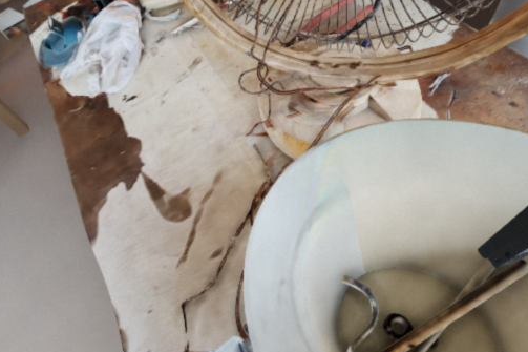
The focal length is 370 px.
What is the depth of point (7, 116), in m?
1.721
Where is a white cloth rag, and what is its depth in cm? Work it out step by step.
Pixel: (103, 62)
Edges: (81, 97), (138, 7)
Span in pixels = √((138 - 81)² + (97 - 7)²) = 107 px
Real span ≈ 21.0 cm
Distance from the camera = focal length · real span / span in pixels = 370 · 21.0 / 107 = 72.6 cm
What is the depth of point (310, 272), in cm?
17.6
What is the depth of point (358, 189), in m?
0.178
